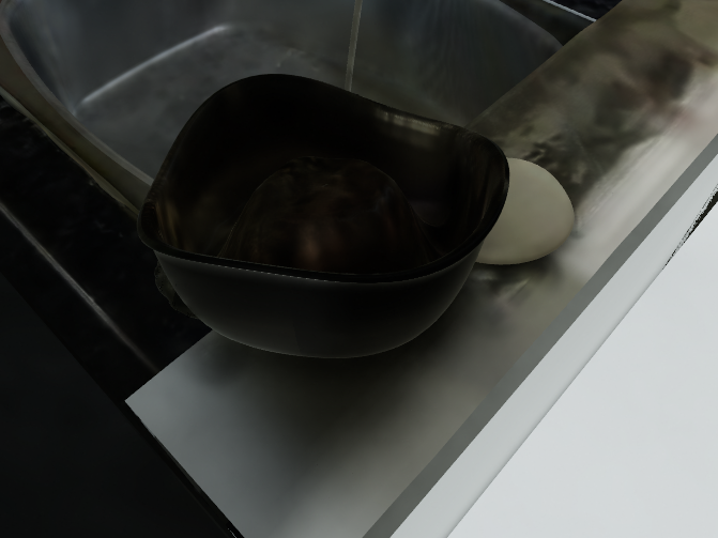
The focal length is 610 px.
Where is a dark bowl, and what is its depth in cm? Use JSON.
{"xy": [276, 213], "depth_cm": 18.1}
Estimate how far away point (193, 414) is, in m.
0.196
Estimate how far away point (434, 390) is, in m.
0.197
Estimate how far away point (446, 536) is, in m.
0.615
